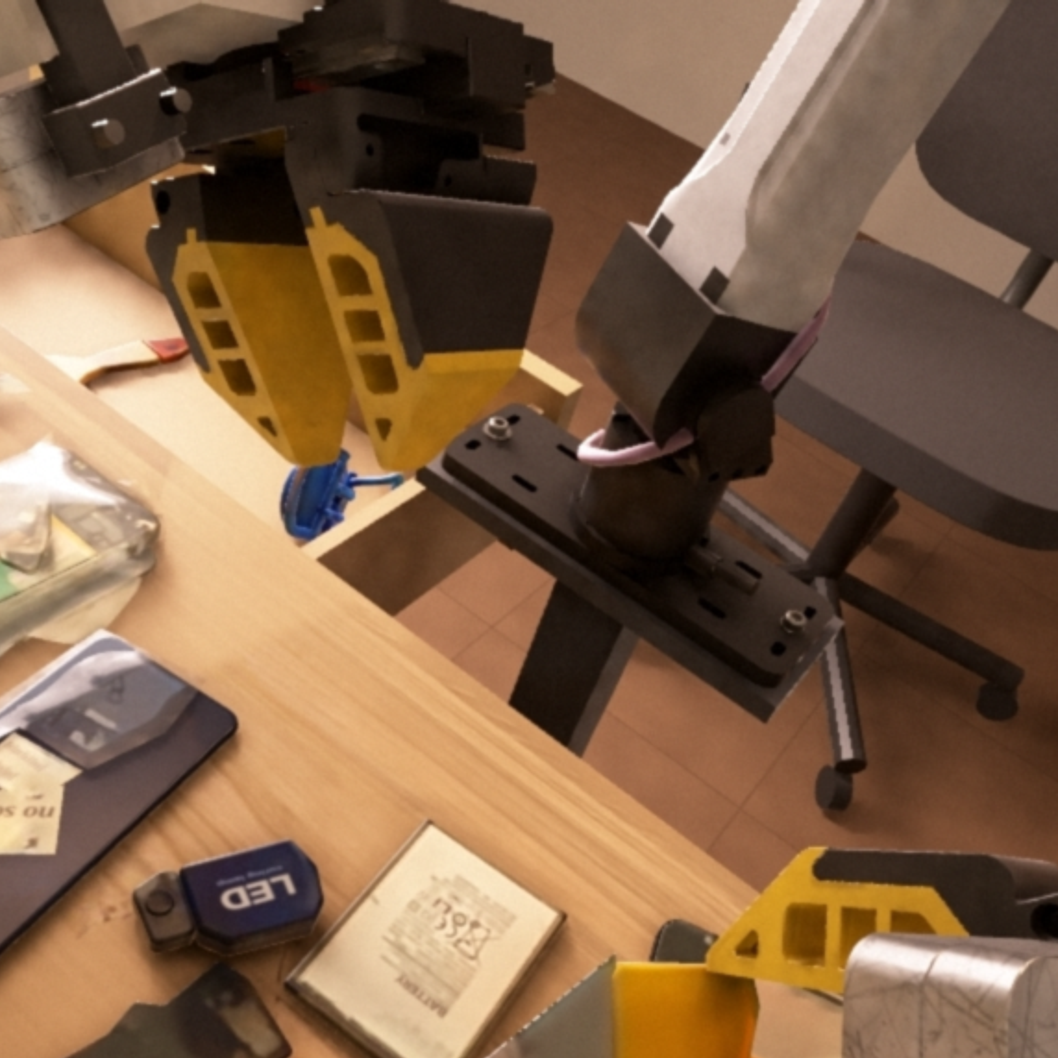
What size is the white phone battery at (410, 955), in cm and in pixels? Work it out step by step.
True size ≈ 6.1 cm
Opposite edges: (346, 910), (497, 1017)
Apparent size = √((497 − 346)² + (1017 − 910)²) = 185 px
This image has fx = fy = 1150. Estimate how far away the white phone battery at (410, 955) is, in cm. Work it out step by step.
Depth = focal length × true size ÷ apparent size = 1150 × 6.1 ÷ 185 = 37.9 cm
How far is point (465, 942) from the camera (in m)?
0.39
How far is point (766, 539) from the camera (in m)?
1.66
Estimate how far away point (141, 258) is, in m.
0.87
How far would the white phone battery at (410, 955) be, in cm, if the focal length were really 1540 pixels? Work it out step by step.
Depth = focal length × true size ÷ apparent size = 1540 × 6.1 ÷ 185 = 50.8 cm
